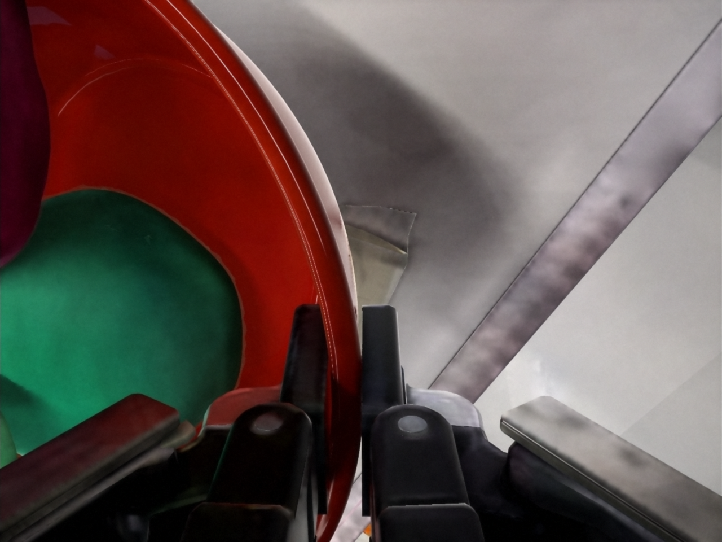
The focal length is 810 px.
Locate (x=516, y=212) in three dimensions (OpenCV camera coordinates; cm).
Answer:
(3.8, -1.4, 19.6)

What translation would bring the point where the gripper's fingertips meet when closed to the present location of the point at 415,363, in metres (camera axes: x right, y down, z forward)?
(0.018, 0.012, 0.068)

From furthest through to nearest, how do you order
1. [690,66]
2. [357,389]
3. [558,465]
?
[690,66]
[357,389]
[558,465]

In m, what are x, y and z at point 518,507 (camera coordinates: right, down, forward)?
(0.021, 0.032, 0.110)

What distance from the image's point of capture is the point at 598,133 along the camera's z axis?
0.586ft

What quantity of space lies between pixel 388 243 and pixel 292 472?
11.7 centimetres

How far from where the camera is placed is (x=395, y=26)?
193mm

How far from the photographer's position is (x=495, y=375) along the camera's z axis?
216mm

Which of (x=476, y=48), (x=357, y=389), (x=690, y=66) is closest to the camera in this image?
(x=357, y=389)

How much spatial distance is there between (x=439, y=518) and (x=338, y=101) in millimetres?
138

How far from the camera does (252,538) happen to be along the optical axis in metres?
0.089

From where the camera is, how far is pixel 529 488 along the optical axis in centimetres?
10.6

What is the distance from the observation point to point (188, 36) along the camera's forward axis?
0.123 metres

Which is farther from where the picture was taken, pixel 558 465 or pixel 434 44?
pixel 434 44

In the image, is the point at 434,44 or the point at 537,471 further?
the point at 434,44

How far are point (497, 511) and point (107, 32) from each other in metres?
0.139

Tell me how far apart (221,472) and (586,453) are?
0.047m

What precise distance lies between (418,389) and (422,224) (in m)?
0.084

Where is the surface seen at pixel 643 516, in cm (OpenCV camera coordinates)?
(3.3, 2.8, 9.4)

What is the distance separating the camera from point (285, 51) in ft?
0.694

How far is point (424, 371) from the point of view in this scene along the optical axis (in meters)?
0.229

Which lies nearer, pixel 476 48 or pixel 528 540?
pixel 528 540

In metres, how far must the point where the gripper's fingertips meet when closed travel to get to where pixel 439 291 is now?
0.060

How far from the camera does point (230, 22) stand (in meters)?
0.217

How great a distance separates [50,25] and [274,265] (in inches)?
2.98

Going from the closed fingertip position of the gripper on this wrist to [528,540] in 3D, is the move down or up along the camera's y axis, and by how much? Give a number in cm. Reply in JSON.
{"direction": "down", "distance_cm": 2.2}

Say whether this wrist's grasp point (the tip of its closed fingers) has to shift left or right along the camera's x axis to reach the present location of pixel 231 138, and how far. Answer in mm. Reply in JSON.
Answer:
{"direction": "left", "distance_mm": 27}
